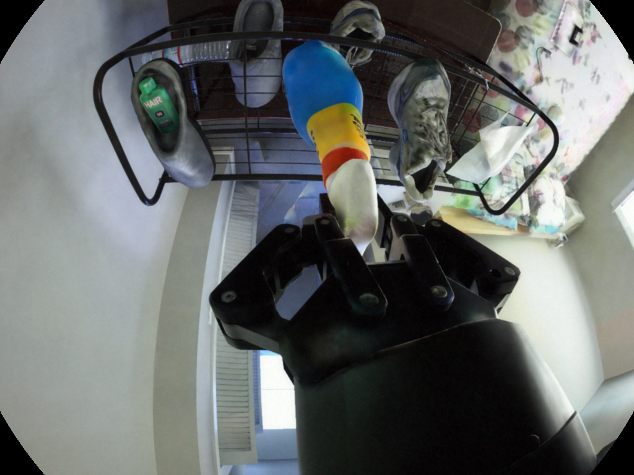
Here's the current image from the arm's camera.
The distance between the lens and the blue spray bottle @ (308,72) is 19.3cm.
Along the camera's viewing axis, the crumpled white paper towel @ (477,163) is 44.8cm out.
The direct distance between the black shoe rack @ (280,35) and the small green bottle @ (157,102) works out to 19.7cm.
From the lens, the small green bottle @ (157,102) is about 26.9cm away.
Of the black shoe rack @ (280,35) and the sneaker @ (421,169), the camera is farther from the sneaker.
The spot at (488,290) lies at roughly 8.7cm from the camera.
